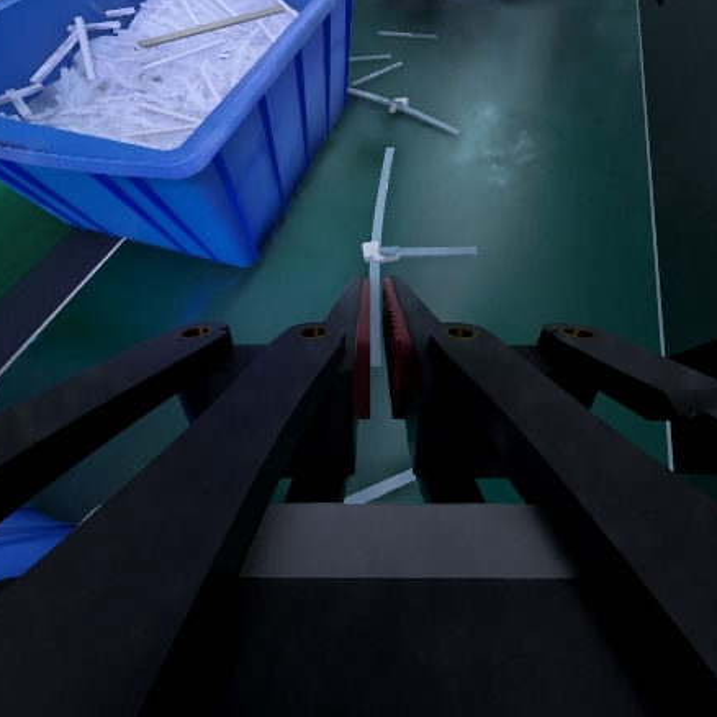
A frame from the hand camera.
Q: Farther one, the white strip at (372, 254) or the beige rod at (180, 33)?
A: the beige rod
Q: Which is at a greater distance from the camera, point (344, 256) or point (256, 76)?
A: point (344, 256)
Q: i need the depth for point (120, 270)
A: approx. 7.3 in
Q: Tell me how far into the scene point (439, 297) sits, measured from the camera.
A: approx. 6.6 in
Q: Roughly how far is the beige rod at (180, 33) from the white strip at (372, 254) in the actual scene?
A: approx. 9.0 in
Q: Out of point (483, 241) and point (523, 67), which one is the farther away?
A: point (523, 67)
